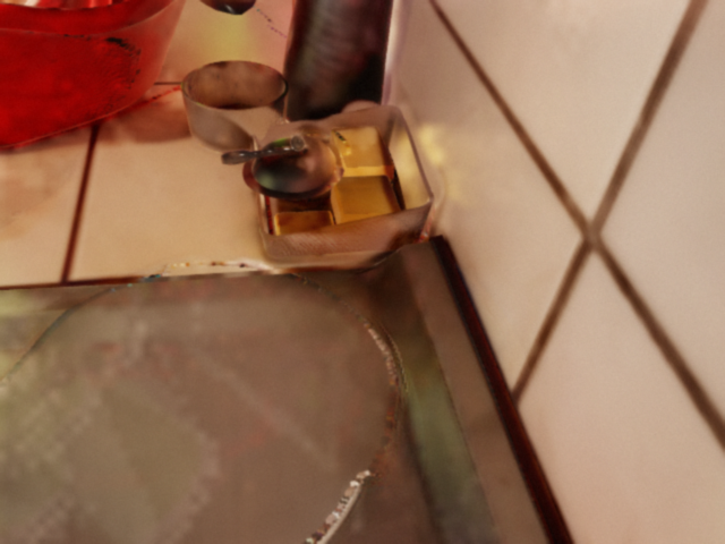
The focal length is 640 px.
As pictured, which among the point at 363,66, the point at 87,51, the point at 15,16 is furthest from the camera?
the point at 363,66

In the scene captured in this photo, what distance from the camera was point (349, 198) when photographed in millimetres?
402

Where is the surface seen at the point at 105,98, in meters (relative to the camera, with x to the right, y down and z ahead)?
(-0.188, -0.127, 0.467)

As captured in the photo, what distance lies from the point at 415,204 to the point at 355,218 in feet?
0.15

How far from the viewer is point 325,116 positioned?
18.35 inches

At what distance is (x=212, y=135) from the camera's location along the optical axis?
45.6 centimetres

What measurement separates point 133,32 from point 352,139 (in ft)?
0.52

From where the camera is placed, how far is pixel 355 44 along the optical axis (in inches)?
17.57

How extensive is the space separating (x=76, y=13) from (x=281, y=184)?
0.16 metres

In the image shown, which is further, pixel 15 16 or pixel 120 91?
pixel 120 91

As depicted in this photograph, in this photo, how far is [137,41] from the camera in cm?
43.0

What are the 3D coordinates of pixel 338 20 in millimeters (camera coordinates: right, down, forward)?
(-17, -171, 434)

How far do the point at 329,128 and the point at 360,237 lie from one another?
0.391 ft

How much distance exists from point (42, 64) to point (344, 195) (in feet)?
0.70

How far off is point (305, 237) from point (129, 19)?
180mm

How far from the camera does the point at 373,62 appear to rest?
464 mm

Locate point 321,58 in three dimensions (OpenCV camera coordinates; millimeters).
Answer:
(-29, -151, 450)

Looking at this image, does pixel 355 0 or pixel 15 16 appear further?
pixel 355 0

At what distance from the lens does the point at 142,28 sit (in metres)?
0.42

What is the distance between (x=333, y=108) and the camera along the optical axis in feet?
1.55

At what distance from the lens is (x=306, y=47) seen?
0.45 metres

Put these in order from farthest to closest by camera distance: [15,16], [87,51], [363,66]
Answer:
[363,66]
[87,51]
[15,16]
